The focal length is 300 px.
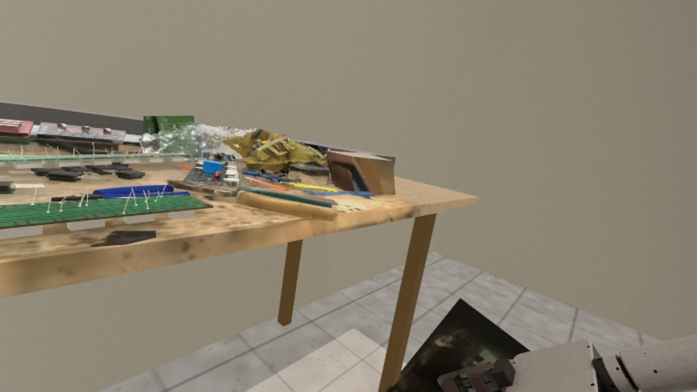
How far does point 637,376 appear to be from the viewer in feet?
1.251

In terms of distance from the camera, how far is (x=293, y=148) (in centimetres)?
64.2

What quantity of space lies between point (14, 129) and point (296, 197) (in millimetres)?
406

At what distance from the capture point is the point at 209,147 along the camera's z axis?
24.31 inches

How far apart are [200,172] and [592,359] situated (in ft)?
2.137

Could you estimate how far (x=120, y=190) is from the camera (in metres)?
0.319

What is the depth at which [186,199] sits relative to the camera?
0.313m

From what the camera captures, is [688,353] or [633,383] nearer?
[688,353]

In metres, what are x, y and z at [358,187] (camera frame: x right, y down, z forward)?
(0.019, -0.015, 0.543)

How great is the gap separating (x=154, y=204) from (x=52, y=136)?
324 mm

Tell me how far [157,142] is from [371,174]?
1.282 feet

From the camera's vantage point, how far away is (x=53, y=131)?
0.491m

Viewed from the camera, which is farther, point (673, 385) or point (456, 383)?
point (456, 383)

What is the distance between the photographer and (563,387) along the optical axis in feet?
1.358

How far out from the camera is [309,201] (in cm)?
38.4

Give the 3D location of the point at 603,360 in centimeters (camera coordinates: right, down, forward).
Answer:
(34.9, 22.6, 41.7)

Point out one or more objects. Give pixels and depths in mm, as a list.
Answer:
- long green circuit board (175, 205): 287 mm
- brown carton (378, 172): 549 mm
